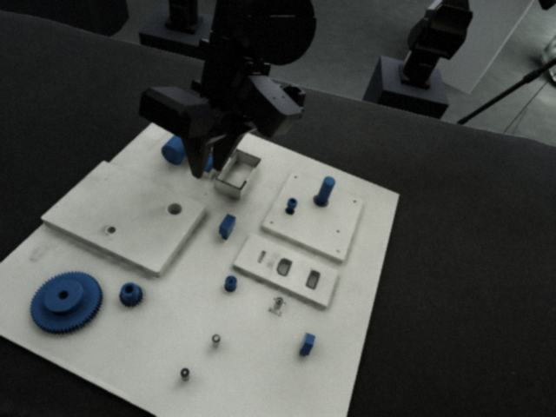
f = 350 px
Operator: How wide should I open the fingers to get around the small blue gear @ (127,295), in inches?
Robot: about 0.9 inches
